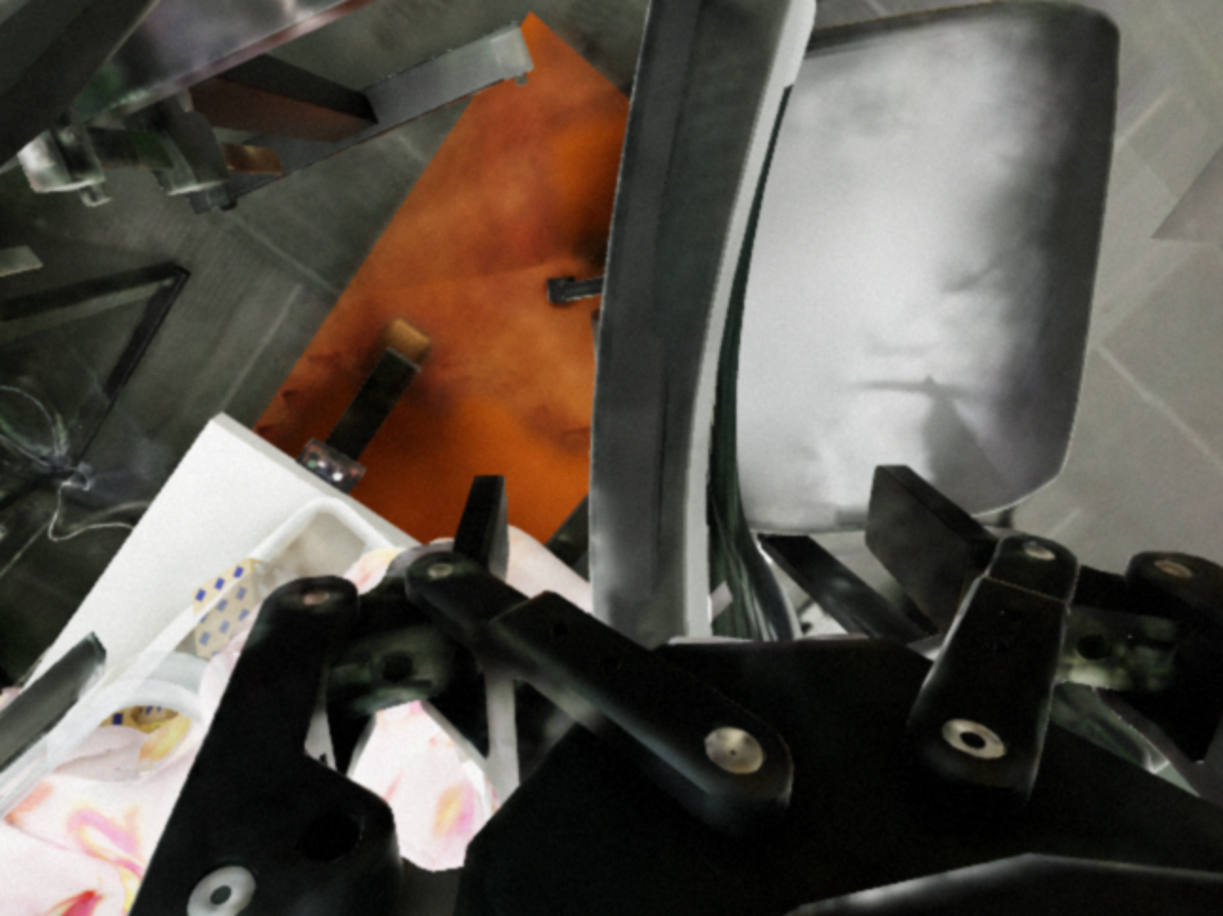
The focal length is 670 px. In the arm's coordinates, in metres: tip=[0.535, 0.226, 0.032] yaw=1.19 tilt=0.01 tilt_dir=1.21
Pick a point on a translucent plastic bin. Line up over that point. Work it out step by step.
Translucent plastic bin: pixel (159, 667)
Spot straight below the gripper: (668, 460)
Error right in the image ≈ -0.246 m
Error up in the image ≈ -0.168 m
Image right, in the arm's axes = (cos(yaw), sin(yaw)) = (cos(1.19), sin(1.19)) = (0.372, 0.928)
Image up, in the arm's axes = (-sin(yaw), cos(yaw)) = (-0.928, 0.372)
Move = error right * image right + error up * image up = -0.246 * (0.372, 0.928) + (-0.168) * (-0.928, 0.372) = (0.064, -0.291) m
Target = tip + move = (0.535, 0.226) + (0.064, -0.291) = (0.599, -0.065) m
Length of the move = sqrt(0.064^2 + (-0.291)^2) = 0.298 m
Lined up before the move (within 0.02 m)? 0.298 >= 0.02, so no
